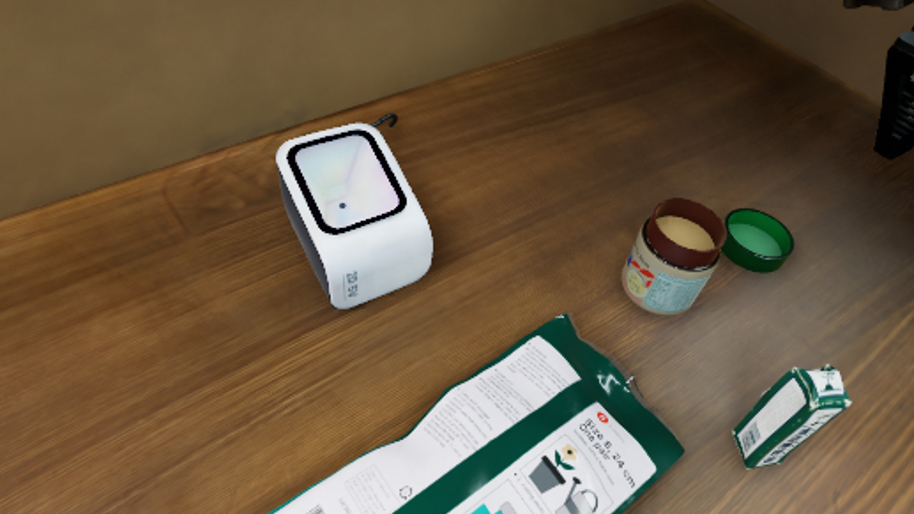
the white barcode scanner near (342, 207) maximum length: 14.0cm.
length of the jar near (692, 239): 10.0cm.
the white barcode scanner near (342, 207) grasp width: 9.5cm.
